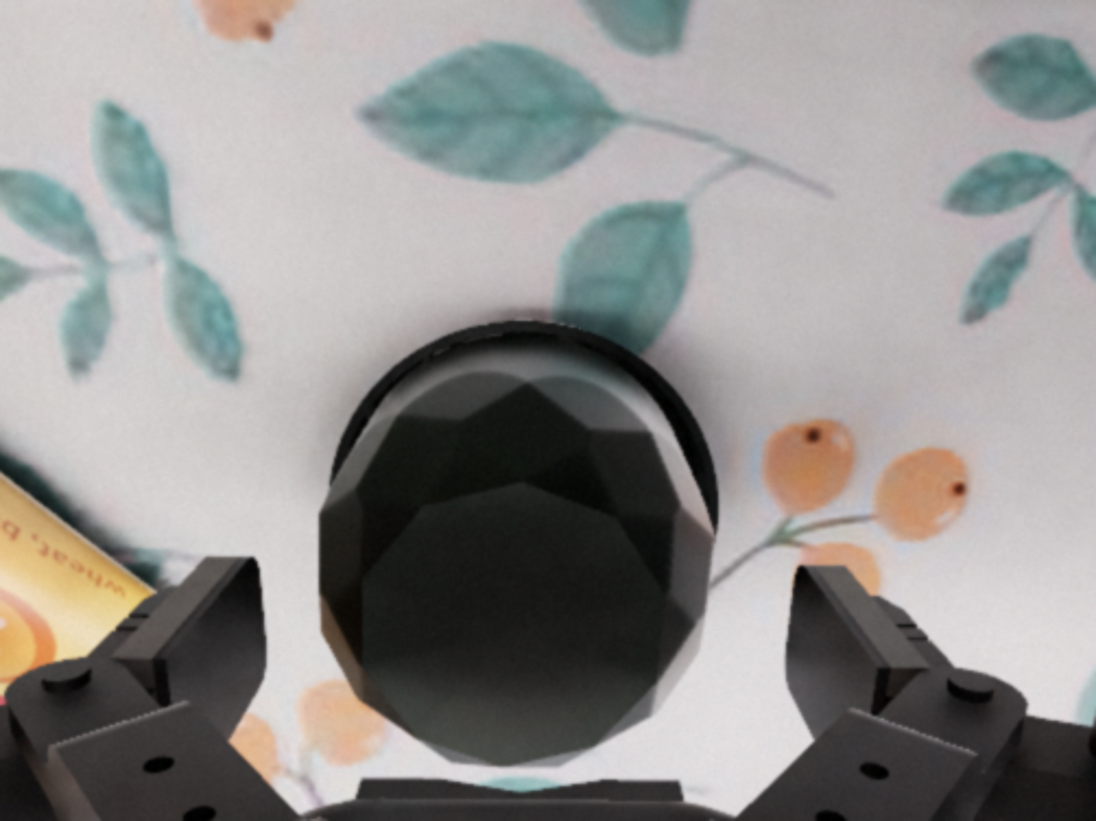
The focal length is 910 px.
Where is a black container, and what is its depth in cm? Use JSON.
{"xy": [516, 640], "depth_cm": 14.6}
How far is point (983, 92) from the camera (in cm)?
18.5
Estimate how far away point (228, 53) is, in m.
0.180
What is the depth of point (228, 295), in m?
0.195
